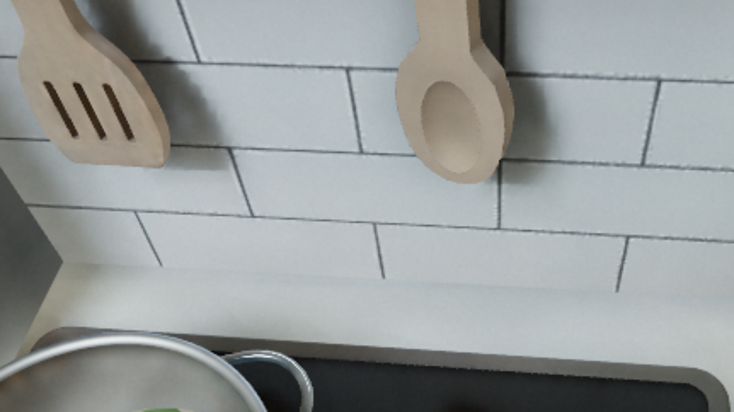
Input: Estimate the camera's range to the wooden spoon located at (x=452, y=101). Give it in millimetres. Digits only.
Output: 248
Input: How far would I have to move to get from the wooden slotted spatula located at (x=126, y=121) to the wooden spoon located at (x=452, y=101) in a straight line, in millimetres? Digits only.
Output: 108
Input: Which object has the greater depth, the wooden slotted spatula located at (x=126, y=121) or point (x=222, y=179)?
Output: point (x=222, y=179)
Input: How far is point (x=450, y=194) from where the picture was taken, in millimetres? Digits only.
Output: 306
